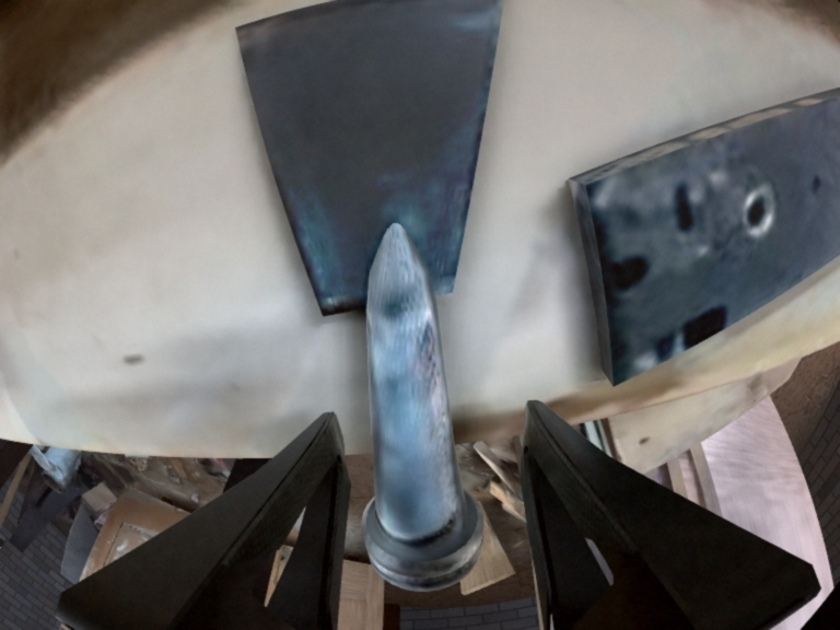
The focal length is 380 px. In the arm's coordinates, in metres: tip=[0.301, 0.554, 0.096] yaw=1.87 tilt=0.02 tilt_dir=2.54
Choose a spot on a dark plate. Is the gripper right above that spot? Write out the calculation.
Dark plate: pixel (651, 263)
Going straight down, the gripper lands at: (427, 386)
Offset right in the image ≈ 0.062 m
Offset up in the image ≈ 0.041 m
Image right, in the arm's axes = (cos(yaw), sin(yaw)) = (cos(1.87), sin(1.87)) = (-0.295, 0.956)
Image up, in the arm's axes = (-sin(yaw), cos(yaw)) = (-0.956, -0.295)
Move = offset right × image right + offset up × image up = 0.062 × (-0.295, 0.956) + 0.041 × (-0.956, -0.295) = (-0.057, 0.047) m
New position = tip + move = (0.301, 0.554) + (-0.057, 0.047) = (0.244, 0.601) m
Length of the move = √((-0.057)² + 0.047²) = 0.074 m
Lined up (within 0.02 m)? 0.074 ≥ 0.02, so no
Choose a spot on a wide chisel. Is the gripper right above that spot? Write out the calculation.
Wide chisel: pixel (387, 229)
Going straight down, the gripper lands at: (427, 386)
Offset right in the image ≈ -0.006 m
Offset up in the image ≈ 0.051 m
Image right, in the arm's axes = (cos(yaw), sin(yaw)) = (cos(1.87), sin(1.87)) = (-0.295, 0.956)
Image up, in the arm's axes = (-sin(yaw), cos(yaw)) = (-0.956, -0.295)
Move = offset right × image right + offset up × image up = -0.006 × (-0.295, 0.956) + 0.051 × (-0.956, -0.295) = (-0.047, -0.021) m
New position = tip + move = (0.301, 0.554) + (-0.047, -0.021) = (0.254, 0.533) m
Length of the move = √((-0.047)² + (-0.021)²) = 0.051 m
Lined up (within 0.02 m)? 0.051 ≥ 0.02, so no
